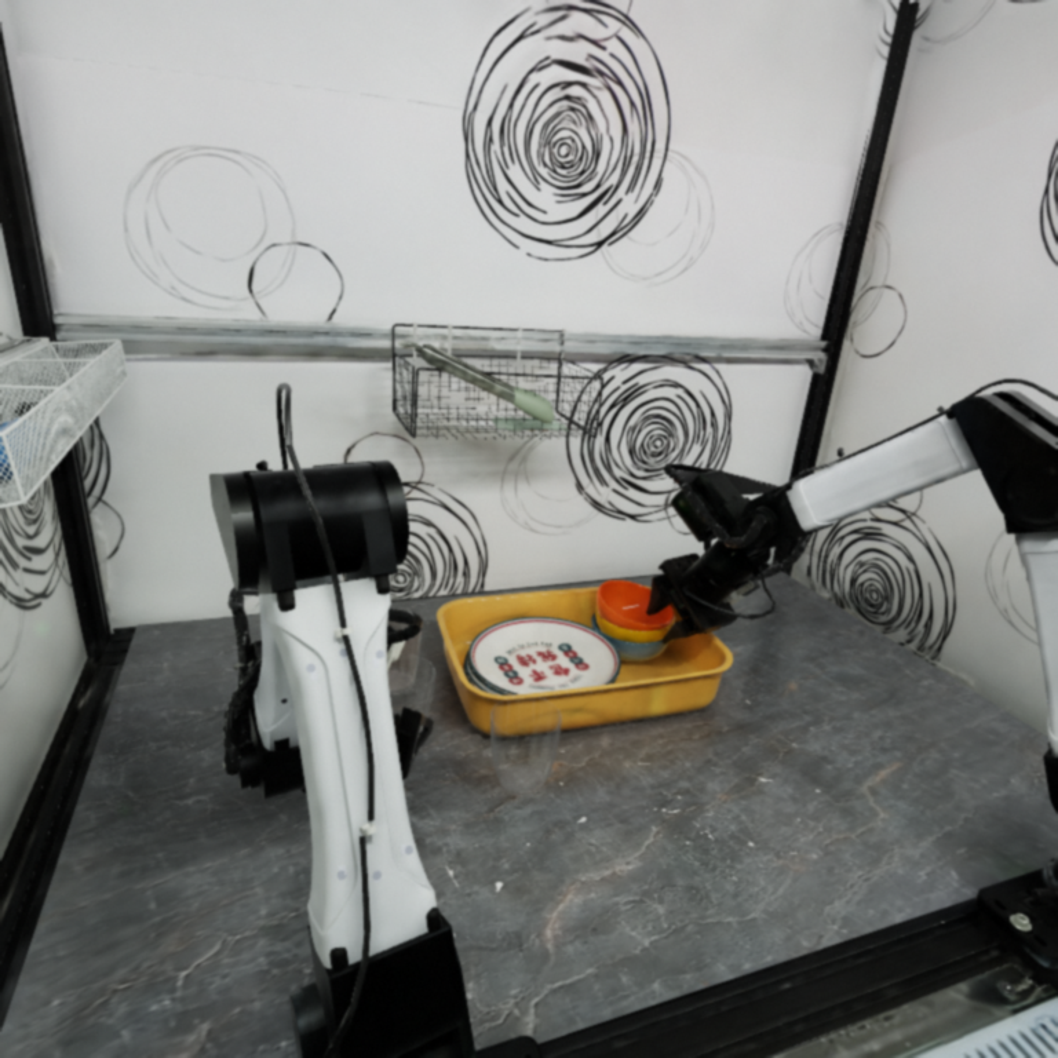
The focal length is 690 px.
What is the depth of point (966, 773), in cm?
80.2
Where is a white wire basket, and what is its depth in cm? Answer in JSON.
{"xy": [101, 391], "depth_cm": 73.5}
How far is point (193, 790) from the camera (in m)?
0.701
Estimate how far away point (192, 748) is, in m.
0.758
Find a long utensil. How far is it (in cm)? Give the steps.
Position in the image: (504, 391)
Opposite edges: (404, 340), (553, 414)
Span in pixels = √((553 - 404)² + (414 - 340)²) = 166 px
True span ≈ 21.4 cm
Depth = focal length · true span / span in pixels = 690 · 21.4 / 166 = 89.0 cm
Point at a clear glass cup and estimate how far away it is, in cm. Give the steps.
Position in the image: (525, 755)
Opposite edges: (526, 696), (526, 795)
Span in pixels = 795 - 696 = 99 px
True span ≈ 10.1 cm
Depth = focal length · true span / span in pixels = 690 · 10.1 / 99 = 70.4 cm
